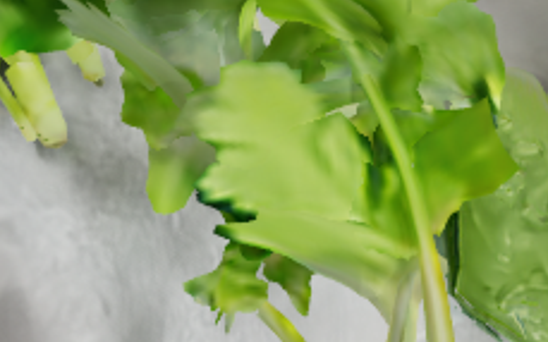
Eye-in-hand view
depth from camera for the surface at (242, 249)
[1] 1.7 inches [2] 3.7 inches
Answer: 2
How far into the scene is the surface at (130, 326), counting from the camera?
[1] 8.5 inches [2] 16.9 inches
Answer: 1
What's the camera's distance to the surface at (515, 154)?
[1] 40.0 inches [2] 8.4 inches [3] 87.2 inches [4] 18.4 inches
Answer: 2
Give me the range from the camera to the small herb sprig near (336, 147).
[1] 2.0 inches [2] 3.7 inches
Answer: 2
